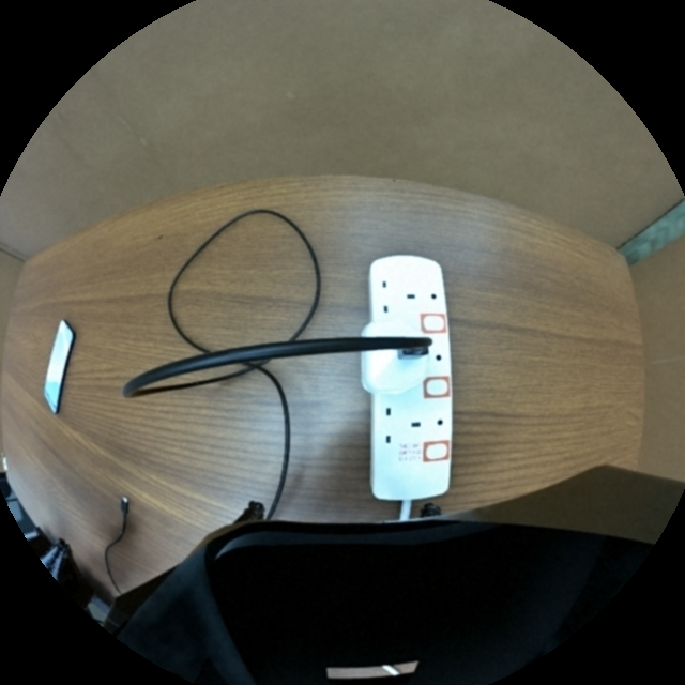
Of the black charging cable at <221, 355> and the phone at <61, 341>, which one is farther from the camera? phone
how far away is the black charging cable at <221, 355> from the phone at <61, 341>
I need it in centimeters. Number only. 49.7
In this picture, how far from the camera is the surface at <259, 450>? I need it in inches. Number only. 8.6
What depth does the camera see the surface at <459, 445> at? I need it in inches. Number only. 8.2
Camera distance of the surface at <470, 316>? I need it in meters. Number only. 0.229
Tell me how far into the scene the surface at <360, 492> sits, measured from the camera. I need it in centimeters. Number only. 20.6
